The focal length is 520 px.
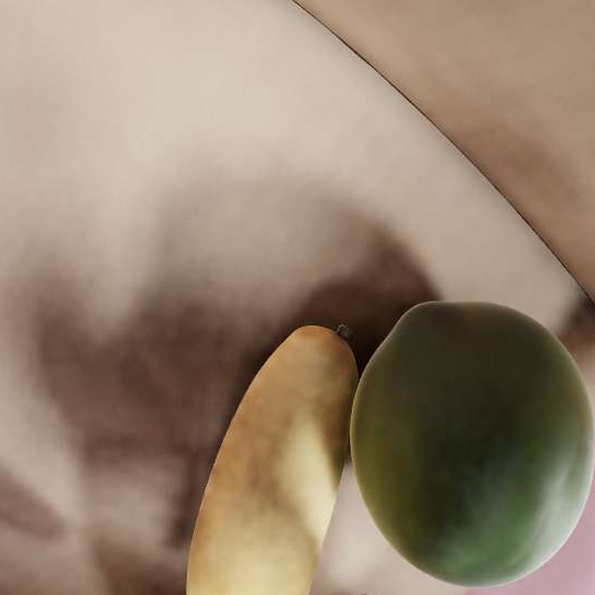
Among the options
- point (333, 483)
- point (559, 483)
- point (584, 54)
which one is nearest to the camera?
point (584, 54)

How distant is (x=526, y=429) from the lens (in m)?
0.086

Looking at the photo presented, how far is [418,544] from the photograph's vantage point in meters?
0.099

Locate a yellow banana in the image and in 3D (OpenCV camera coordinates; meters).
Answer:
(301, 443), at (0.001, 0.029, 0.101)

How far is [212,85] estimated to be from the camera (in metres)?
0.105

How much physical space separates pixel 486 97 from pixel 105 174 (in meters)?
0.082

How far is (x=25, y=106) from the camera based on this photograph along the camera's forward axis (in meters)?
0.094

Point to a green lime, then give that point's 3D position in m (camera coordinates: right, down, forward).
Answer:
(437, 469), at (0.026, 0.032, 0.091)

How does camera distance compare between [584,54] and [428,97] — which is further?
[428,97]

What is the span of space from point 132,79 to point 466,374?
89mm

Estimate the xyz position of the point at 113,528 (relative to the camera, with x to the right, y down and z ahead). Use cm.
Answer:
(-4.8, 6.5, 12.8)

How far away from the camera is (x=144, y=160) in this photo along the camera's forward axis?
0.345ft

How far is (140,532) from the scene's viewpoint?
0.429ft

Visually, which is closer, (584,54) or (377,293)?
(584,54)

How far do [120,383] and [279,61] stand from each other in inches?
3.29

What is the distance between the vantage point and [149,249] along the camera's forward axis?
11.1 centimetres

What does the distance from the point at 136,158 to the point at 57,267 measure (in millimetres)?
30

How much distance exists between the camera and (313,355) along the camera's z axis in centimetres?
10.4

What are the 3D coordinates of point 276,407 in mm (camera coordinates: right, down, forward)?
(-4, 22, 103)
